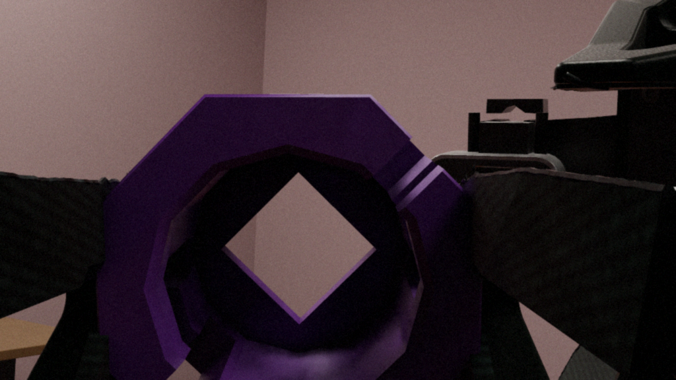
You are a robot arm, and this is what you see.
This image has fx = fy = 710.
Operator: checking depth order, the spot at pixel column 356, row 116 or the spot at pixel column 350, row 182 nearer the camera?
Robot: The spot at pixel column 356, row 116 is nearer the lens.
Operator: How far away from the viewer does the nut at column 168, row 232 sit, in inches? Round it.
Robot: Maybe 3 inches.
Operator: how far away is the spot at pixel column 542, row 136 from the camera in this shot
I need it in inches. Round it.
Robot: The camera is 9 inches from the spot at pixel column 542, row 136.
